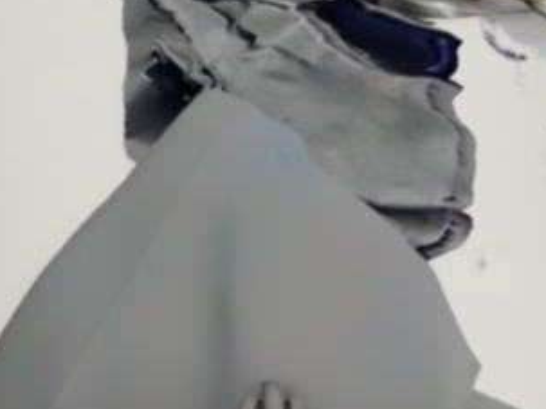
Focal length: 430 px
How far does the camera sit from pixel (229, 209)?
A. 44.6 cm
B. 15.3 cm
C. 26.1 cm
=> C
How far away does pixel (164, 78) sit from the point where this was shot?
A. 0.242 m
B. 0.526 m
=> B
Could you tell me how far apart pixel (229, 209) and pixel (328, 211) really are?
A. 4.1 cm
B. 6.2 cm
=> B
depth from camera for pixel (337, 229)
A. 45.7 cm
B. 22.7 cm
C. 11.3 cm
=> B
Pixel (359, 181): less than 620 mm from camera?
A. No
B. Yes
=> B
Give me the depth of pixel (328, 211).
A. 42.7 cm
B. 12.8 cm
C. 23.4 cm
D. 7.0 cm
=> C
